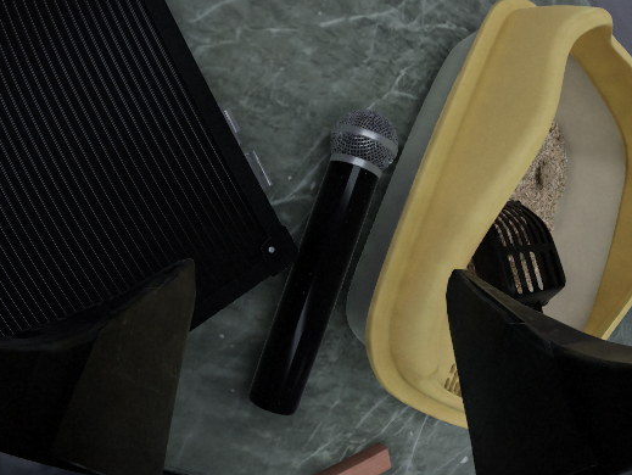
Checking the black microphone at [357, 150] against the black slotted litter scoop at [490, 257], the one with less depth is the black microphone.
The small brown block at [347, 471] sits 363 millimeters from the camera.
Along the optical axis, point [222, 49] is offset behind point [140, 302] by 198 millimeters.
